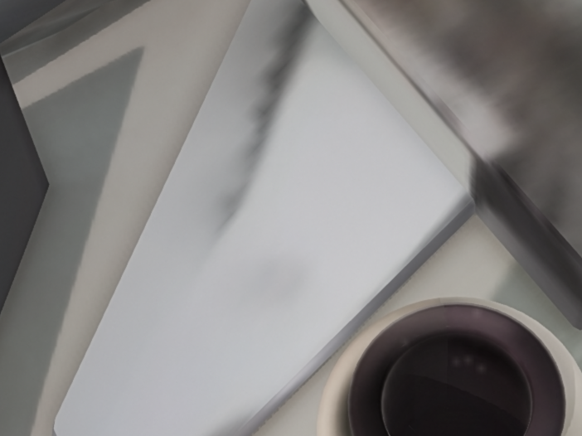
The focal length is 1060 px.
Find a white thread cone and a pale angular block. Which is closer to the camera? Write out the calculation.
White thread cone: at (450, 400), depth: about 19.2 cm
Pale angular block: at (334, 167), depth: about 29.6 cm
Comparison: 19.2 < 29.6
Closer: white thread cone
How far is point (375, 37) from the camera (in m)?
0.28
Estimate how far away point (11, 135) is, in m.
0.27
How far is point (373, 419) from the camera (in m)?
0.15
